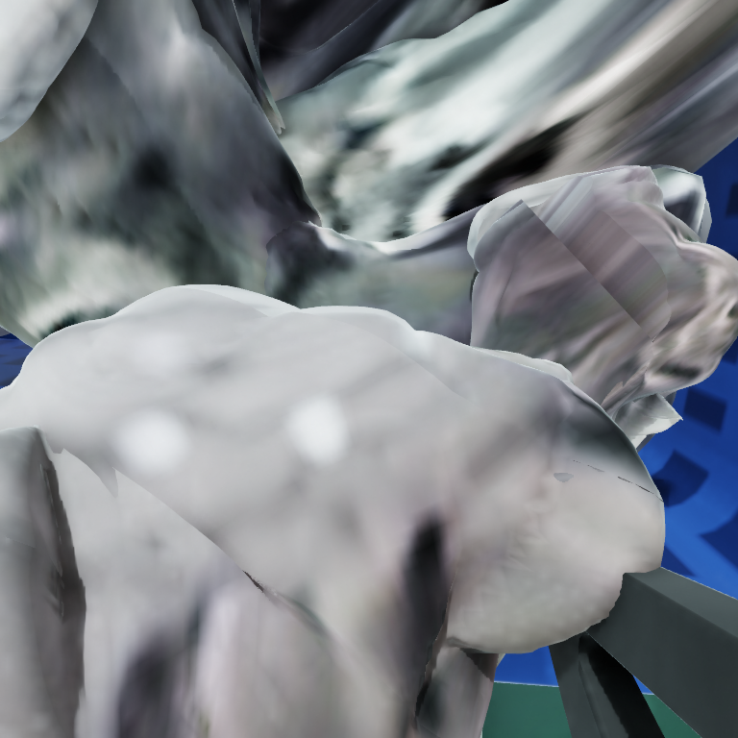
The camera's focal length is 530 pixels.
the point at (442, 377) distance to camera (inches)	3
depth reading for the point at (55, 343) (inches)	3
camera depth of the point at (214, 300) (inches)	3
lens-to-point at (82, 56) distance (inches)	5
